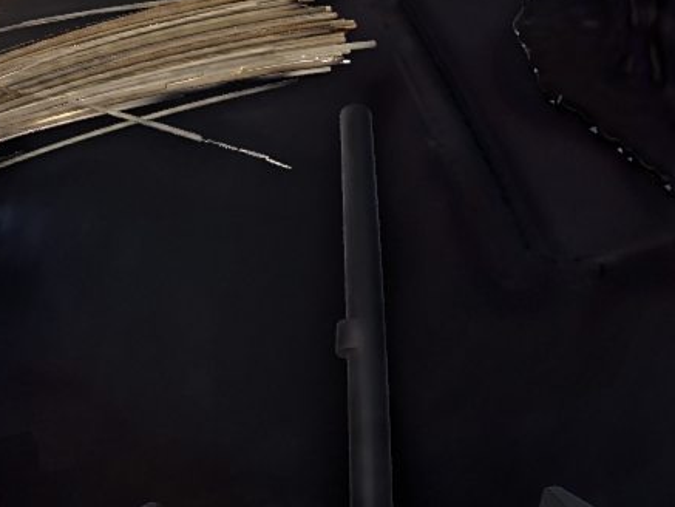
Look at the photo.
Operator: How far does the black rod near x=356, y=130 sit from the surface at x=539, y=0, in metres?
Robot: I get 0.145 metres.
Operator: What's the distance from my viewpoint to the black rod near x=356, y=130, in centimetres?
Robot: Around 20.4 centimetres.
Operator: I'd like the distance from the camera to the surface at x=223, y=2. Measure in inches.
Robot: Depth: 10.0 inches.
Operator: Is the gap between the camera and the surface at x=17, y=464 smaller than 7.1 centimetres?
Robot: No
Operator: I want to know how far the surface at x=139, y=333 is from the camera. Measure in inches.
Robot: Estimated at 7.1 inches.
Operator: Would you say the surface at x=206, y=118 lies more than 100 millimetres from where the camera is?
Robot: Yes
